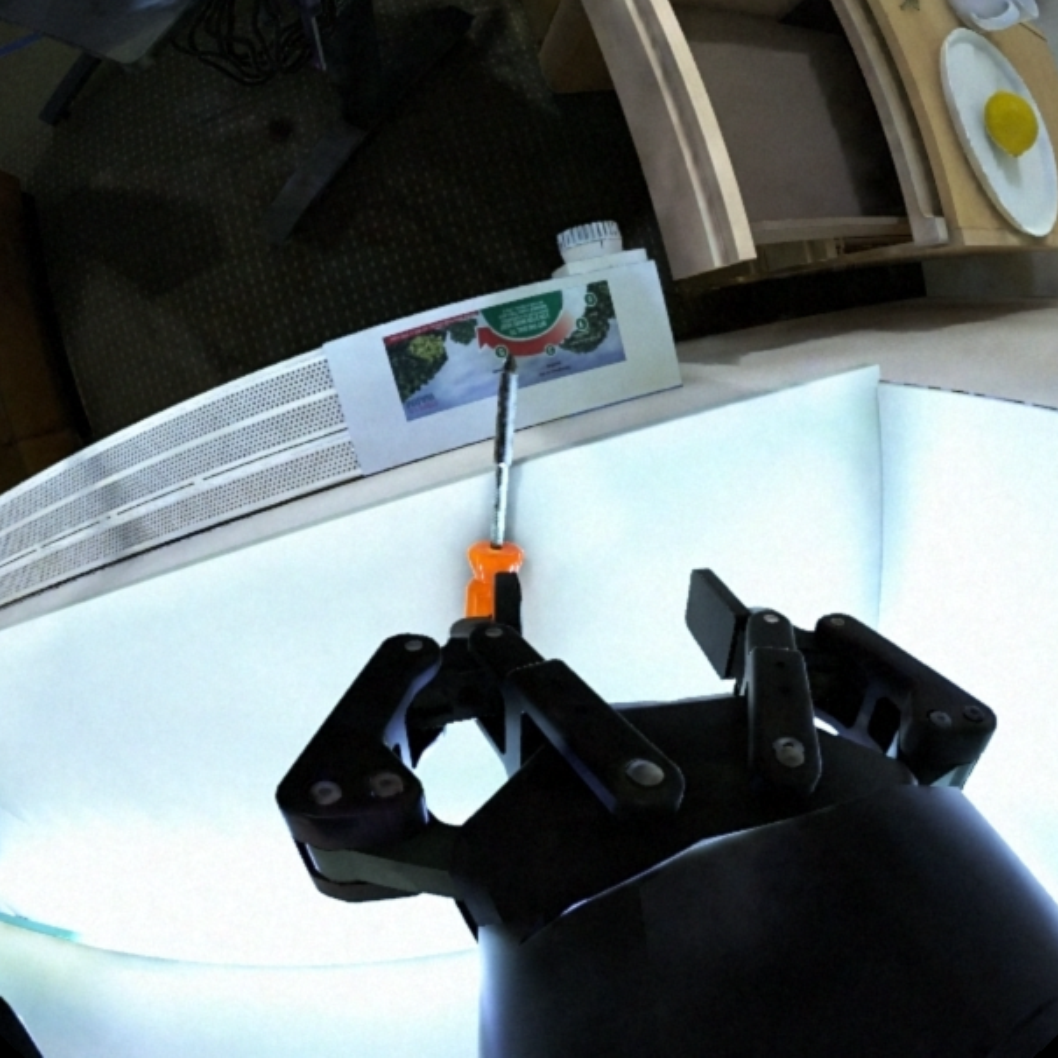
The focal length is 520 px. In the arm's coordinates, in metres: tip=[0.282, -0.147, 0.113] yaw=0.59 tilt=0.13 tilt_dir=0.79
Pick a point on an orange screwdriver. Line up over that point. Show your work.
Orange screwdriver: pixel (494, 557)
Going straight down, the gripper lands at: (535, 500)
Offset right in the picture: about -0.026 m
Offset up in the picture: about -0.022 m
Picture right, in the arm's axes = (cos(yaw), sin(yaw)) = (cos(0.59), sin(0.59)) = (0.831, 0.556)
Picture up, in the arm's axes = (-sin(yaw), cos(yaw)) = (-0.556, 0.831)
Move = offset right * picture right + offset up * picture up = -0.026 * (0.831, 0.556) + (-0.022) * (-0.556, 0.831) = (-0.009, -0.033) m
New position = tip + move = (0.282, -0.147) + (-0.009, -0.033) = (0.273, -0.180) m
Distance to move = sqrt((-0.009)^2 + (-0.033)^2) = 0.034 m
Lined up before the move (within 0.02 m)? 0.034 >= 0.02, so no
